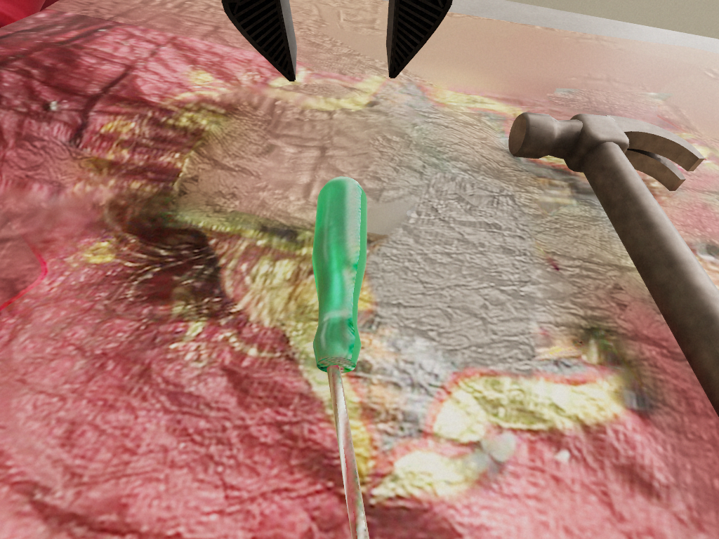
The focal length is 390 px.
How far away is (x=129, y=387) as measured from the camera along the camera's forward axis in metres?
0.141

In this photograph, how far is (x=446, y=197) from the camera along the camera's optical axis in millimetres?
231

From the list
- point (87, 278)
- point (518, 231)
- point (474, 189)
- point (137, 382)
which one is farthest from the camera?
point (474, 189)

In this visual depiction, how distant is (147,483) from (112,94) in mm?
210

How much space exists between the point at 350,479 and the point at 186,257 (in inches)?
4.86

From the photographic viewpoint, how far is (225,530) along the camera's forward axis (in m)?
0.116

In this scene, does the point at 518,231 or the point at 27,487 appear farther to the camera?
the point at 518,231

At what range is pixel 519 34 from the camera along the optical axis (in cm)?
41.5

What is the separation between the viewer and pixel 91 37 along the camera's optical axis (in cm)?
25.4

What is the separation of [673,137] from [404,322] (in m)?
0.213

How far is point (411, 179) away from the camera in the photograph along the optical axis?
0.240 metres

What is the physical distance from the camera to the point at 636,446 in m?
0.143

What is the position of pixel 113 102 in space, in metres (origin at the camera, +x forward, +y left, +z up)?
(0.223, 0.139, 0.094)

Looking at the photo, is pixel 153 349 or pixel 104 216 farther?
pixel 104 216

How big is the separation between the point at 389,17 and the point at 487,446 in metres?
0.197

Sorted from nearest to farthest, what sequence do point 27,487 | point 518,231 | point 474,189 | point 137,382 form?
point 27,487, point 137,382, point 518,231, point 474,189

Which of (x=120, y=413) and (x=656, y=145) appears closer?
(x=120, y=413)

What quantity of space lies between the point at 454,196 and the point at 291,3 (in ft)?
0.987

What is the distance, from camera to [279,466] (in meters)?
0.127

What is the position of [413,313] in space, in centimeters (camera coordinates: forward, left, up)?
(17.2, -2.3, -1.9)

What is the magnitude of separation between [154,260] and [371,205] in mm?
113

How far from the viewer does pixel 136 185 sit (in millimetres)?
204

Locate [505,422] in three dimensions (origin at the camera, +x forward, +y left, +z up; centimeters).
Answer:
(14.3, -5.3, -5.5)
